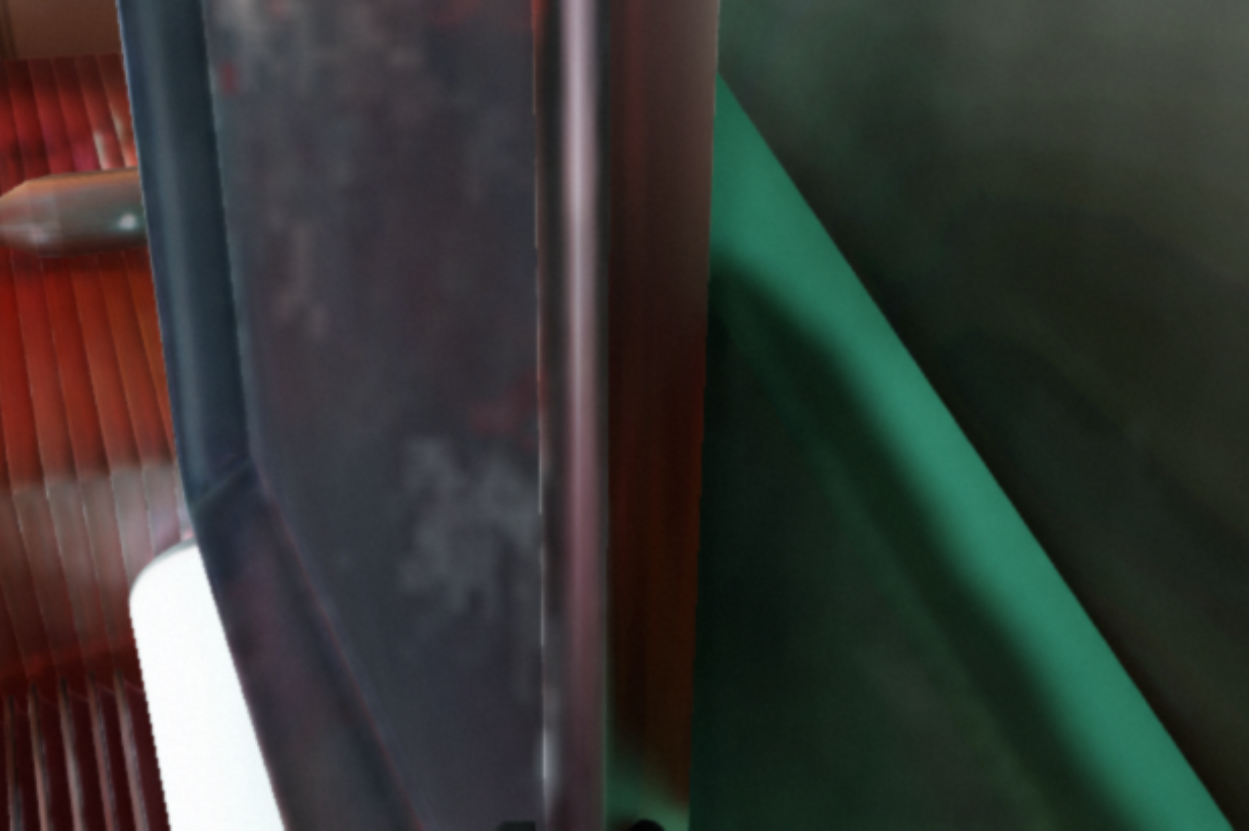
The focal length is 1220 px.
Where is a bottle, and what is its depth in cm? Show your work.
Position in the image: (41, 232)
Endpoints: (56, 174), (66, 256)
Apparent size = sqrt((66 - 56)^2 + (256 - 174)^2) = 83 px
Physical size: about 3.2 cm
Depth = focal length * physical size / apparent size = 1220 * 3.2 / 83 = 47.0 cm
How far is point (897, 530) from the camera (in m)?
0.094
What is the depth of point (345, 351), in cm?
22.5
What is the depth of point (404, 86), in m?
0.164
